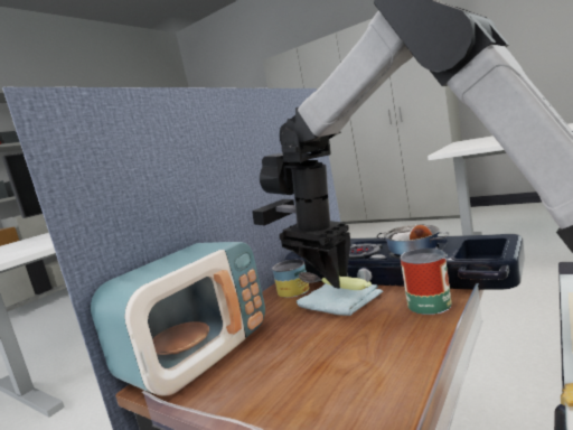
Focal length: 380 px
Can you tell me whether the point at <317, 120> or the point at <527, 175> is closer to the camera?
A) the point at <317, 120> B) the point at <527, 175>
B
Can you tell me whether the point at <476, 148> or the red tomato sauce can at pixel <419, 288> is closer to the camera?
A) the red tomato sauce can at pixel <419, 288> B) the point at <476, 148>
A
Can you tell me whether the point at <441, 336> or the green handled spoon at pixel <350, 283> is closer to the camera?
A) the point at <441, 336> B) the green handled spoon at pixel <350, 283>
A
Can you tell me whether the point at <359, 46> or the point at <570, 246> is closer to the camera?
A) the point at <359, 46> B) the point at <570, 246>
B
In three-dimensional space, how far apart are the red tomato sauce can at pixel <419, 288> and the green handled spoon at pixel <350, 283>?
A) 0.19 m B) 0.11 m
B
